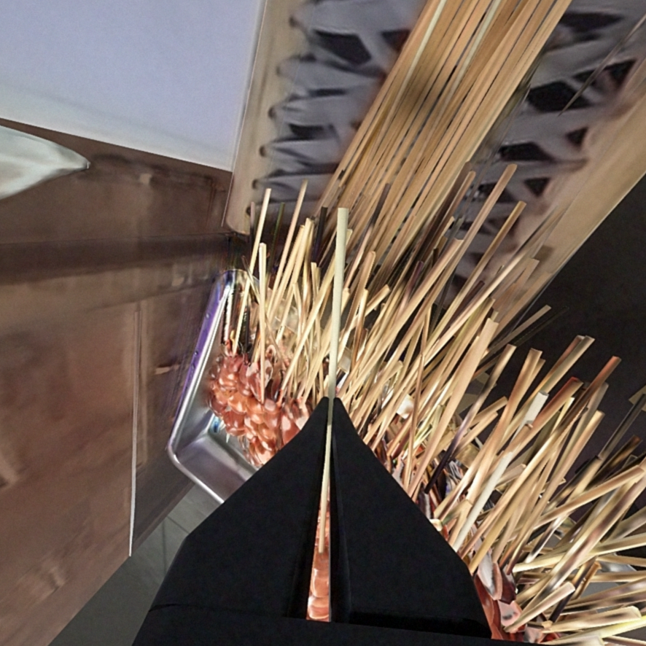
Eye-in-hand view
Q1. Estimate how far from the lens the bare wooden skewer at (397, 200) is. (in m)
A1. 0.166 m

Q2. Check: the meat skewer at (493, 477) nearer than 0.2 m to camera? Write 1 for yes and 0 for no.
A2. 1

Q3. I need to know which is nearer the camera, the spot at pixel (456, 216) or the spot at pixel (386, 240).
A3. the spot at pixel (456, 216)

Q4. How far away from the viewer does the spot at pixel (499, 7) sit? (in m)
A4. 0.122 m

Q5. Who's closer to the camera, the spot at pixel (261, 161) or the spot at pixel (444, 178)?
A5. the spot at pixel (444, 178)

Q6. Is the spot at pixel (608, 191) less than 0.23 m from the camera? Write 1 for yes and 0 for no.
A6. 1

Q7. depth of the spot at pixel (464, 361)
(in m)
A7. 0.125 m

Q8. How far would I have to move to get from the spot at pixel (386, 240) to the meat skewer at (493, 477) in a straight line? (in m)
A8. 0.159 m

